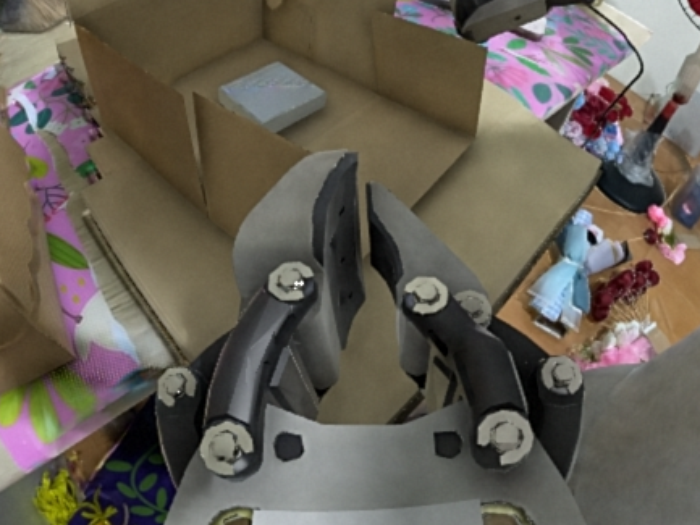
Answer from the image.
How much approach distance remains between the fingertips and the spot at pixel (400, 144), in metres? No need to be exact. 0.10 m or so.
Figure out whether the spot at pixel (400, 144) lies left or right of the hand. Right for the spot at pixel (400, 144).
